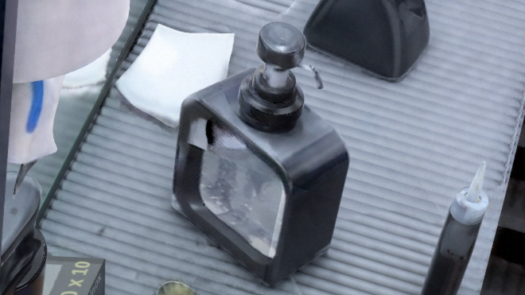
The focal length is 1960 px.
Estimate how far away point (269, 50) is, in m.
1.209
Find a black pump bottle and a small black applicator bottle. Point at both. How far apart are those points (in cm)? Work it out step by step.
Black pump bottle: pixel (289, 183), depth ≈ 123.4 cm
Small black applicator bottle: pixel (460, 234), depth ≈ 123.4 cm
Offset across the image ≈ 11.3 cm
Depth offset = 123.4 − 123.4 = 0.0 cm
Total distance = √(offset across the image² + depth offset²) = √(11.3² + 0.0²) = 11.3 cm
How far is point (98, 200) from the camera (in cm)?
134.0
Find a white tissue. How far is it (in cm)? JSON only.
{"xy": [203, 55], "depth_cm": 145.6}
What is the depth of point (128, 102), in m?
1.417
